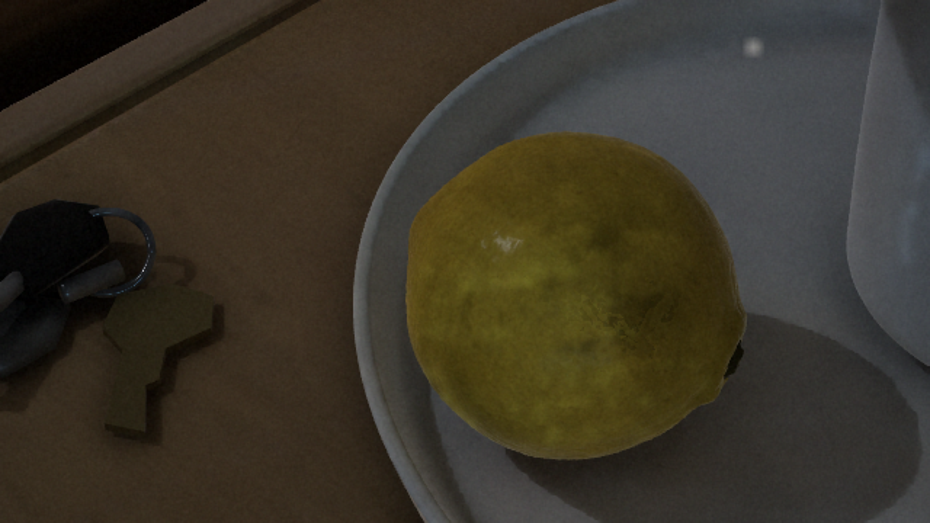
Ignore everything else; how wide is the yellow lemon? Answer in cm.

6.6 centimeters.

